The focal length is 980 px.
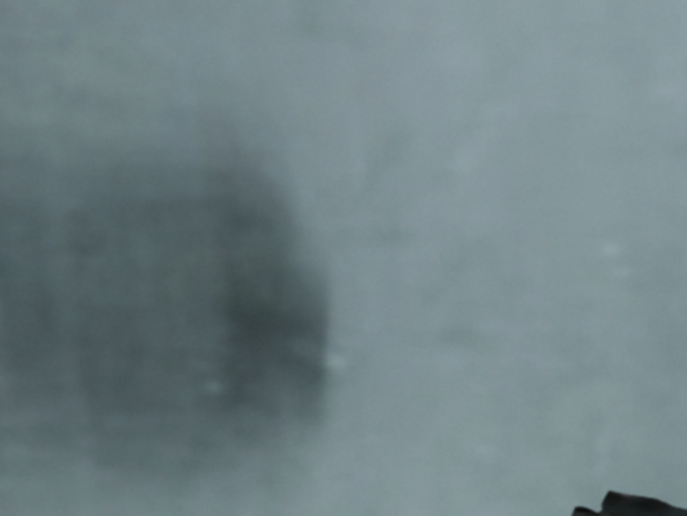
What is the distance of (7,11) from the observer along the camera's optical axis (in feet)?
0.517

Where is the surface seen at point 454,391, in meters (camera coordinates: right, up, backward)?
(0.018, -0.022, -0.164)

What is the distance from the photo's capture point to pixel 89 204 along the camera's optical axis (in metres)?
0.165

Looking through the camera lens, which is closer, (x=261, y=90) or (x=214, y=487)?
(x=261, y=90)

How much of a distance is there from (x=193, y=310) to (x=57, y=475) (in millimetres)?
42

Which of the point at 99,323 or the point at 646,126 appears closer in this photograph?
the point at 646,126

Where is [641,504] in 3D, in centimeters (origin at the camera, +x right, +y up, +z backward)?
(2.9, -2.4, -9.6)

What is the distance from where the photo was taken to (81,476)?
0.180m

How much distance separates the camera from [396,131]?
153 mm

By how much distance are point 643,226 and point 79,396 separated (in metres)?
0.100

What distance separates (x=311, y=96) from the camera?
6.06 inches

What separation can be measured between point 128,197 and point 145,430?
4.2 cm

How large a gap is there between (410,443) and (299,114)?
58 mm

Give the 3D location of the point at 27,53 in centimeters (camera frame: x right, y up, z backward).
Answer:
(-5.1, 3.3, -15.9)

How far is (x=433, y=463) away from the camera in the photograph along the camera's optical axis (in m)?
0.168

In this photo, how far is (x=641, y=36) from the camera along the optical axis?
142mm

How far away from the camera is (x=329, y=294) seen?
0.534 ft

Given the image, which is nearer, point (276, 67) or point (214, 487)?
point (276, 67)

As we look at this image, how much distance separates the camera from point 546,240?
0.154 meters

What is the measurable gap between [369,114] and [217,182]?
0.028m
